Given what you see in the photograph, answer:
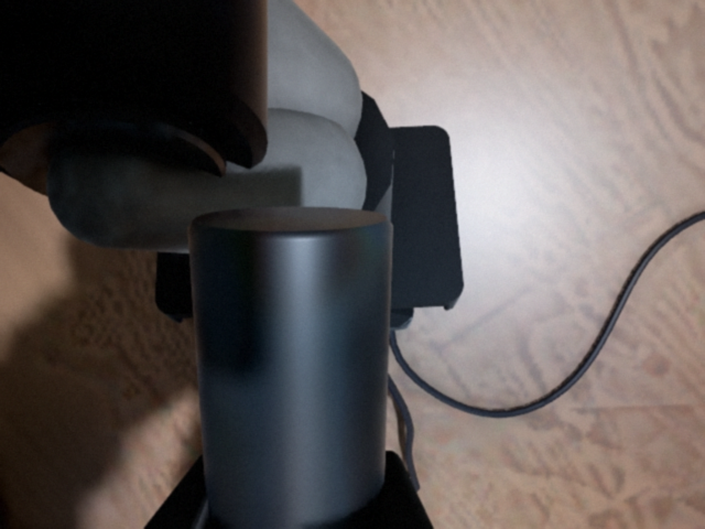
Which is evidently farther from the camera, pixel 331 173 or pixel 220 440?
pixel 331 173

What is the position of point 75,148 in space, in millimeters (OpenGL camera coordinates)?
(-49, 20, -119)

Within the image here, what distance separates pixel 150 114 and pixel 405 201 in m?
0.13

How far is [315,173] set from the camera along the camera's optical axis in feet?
0.51

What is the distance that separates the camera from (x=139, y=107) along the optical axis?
113mm

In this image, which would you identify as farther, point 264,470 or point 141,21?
point 141,21

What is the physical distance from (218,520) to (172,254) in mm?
157

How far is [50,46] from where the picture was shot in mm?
105

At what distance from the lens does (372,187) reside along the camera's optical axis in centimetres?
18.4

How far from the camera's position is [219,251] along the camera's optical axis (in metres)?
0.07

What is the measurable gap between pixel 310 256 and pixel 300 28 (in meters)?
0.11

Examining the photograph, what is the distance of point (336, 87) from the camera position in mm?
170

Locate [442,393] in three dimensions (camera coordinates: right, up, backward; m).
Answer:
(0.048, -0.069, -0.360)

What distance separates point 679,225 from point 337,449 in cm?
31.8

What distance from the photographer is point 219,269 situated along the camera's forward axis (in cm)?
7.3

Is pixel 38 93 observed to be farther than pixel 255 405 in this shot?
Yes

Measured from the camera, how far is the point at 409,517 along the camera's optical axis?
0.08 metres

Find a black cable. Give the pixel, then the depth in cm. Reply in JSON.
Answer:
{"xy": [582, 368], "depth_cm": 35.5}
